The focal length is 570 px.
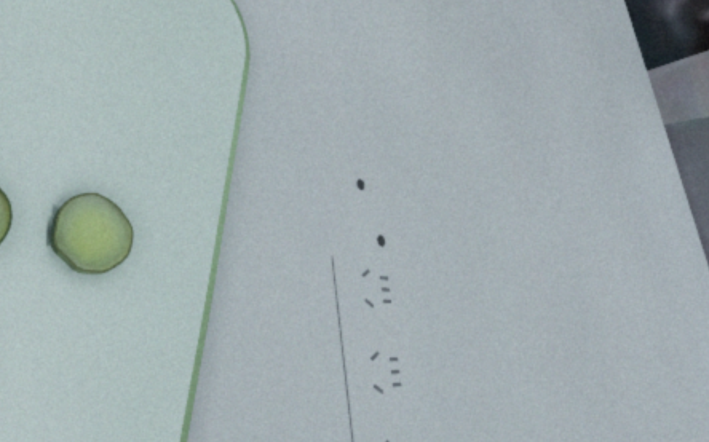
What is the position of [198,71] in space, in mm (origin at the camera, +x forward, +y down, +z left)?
(257, -72, 77)

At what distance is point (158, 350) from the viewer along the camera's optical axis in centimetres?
21.4

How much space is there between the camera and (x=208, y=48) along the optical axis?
264 mm

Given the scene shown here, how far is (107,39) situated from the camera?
0.725 feet

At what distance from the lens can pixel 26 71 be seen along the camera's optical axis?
0.19 metres

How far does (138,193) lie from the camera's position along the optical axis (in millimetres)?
219

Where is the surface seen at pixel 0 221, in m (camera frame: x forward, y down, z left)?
(0.170, 0.001, 0.121)

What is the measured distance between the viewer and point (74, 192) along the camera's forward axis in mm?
197

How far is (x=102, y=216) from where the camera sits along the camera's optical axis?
0.20 metres

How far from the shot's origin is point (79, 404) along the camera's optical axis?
0.610 feet

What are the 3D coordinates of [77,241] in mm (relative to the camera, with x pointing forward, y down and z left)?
(190, 8, 103)

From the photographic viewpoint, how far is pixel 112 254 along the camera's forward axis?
0.657 ft
